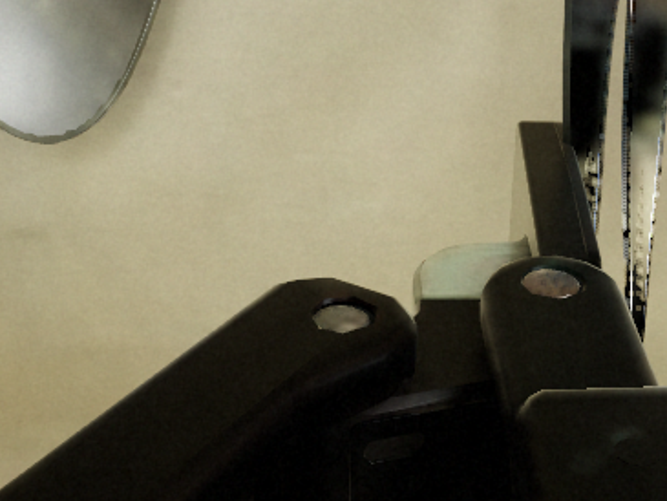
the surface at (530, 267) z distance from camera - 13 centimetres
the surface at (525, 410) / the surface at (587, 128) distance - 6 centimetres
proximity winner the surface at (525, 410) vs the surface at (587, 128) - the surface at (525, 410)
